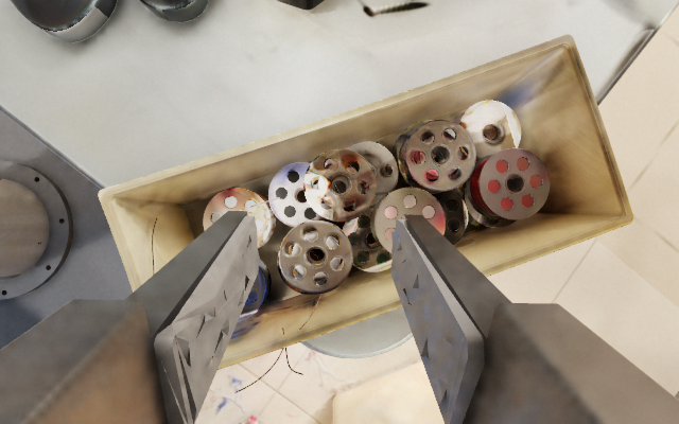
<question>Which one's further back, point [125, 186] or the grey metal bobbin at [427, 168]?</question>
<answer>That would be the grey metal bobbin at [427, 168].</answer>
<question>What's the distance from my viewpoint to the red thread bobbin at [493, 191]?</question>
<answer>Roughly 10.8 cm from the viewpoint.</answer>
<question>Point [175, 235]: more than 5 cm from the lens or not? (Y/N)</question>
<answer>Y.</answer>
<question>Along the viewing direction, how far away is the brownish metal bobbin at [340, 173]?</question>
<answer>The brownish metal bobbin at [340, 173] sits about 10.5 cm away.</answer>
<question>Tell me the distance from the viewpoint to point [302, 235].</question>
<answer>The camera is 10.4 cm from point [302, 235].</answer>
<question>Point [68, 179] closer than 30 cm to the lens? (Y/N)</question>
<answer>N.</answer>
